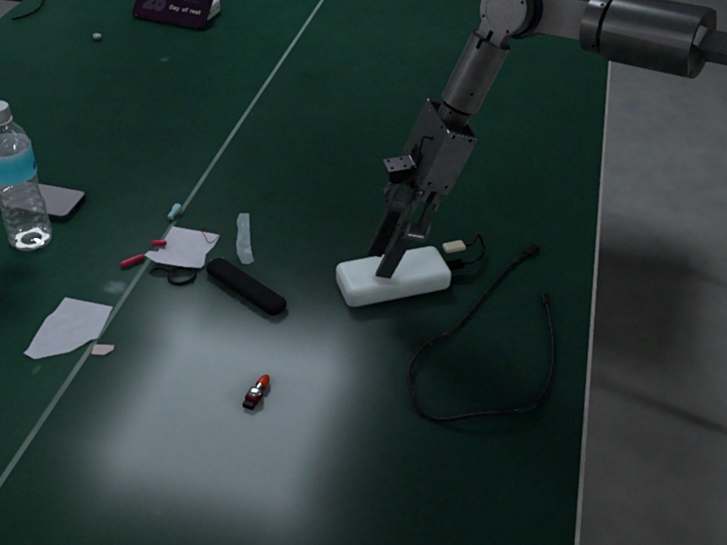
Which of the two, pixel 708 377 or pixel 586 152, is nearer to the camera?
pixel 586 152

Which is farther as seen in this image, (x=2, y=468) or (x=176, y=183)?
(x=176, y=183)

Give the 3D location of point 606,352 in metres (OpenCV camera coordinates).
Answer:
(0.589, 0.195, 2.217)

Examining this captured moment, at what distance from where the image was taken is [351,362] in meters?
1.133

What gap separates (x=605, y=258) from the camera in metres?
2.496

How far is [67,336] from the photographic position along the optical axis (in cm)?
115.6

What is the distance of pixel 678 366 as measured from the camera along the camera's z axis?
7.172 feet

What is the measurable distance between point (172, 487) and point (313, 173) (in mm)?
625

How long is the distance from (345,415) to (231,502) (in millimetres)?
173

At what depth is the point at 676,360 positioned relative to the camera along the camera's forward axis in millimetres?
2202

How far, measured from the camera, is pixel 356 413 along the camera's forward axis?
107.0cm

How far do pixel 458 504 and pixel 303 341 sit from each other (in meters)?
0.302

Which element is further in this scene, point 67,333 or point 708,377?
point 708,377

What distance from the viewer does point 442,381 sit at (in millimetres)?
1111

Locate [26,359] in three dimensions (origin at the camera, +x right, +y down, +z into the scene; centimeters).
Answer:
(-42.1, 10.9, 112.5)

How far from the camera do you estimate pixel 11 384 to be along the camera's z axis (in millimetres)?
1093

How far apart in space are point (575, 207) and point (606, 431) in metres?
0.808
